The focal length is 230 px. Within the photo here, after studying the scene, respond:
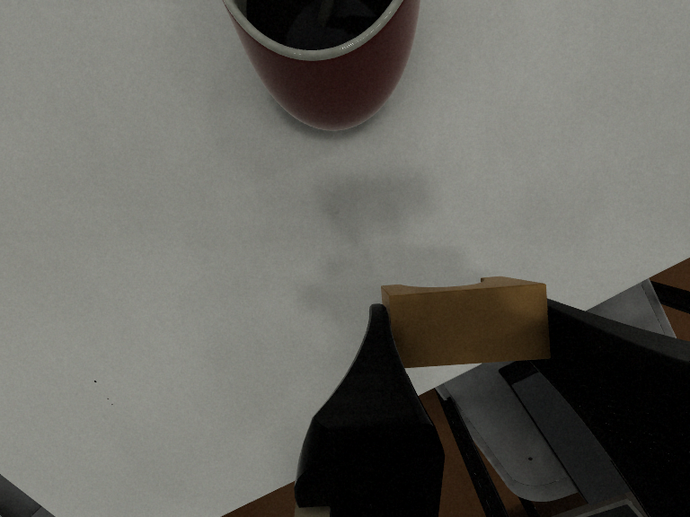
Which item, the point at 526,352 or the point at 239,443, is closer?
the point at 526,352

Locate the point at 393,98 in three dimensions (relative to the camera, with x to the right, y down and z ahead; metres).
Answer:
(0.034, -0.112, 0.162)

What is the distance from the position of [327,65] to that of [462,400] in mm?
714

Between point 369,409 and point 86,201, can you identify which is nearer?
point 369,409

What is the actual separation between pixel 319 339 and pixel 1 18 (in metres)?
0.33

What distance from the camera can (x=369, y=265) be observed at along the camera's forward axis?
19.3cm

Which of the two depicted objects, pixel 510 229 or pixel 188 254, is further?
pixel 188 254

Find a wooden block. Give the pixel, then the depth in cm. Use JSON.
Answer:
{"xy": [518, 307], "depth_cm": 8.7}

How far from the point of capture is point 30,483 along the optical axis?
284 millimetres

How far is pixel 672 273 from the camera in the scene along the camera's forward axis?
898mm

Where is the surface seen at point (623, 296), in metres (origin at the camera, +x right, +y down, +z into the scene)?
(0.590, 0.081, 0.490)

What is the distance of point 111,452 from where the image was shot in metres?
0.26

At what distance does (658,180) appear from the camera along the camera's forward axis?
166mm

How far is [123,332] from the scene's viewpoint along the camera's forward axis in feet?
0.73

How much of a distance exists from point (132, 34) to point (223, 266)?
0.17 m

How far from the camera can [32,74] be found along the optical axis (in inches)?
6.76

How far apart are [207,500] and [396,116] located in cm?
44.9

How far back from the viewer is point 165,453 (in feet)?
0.85
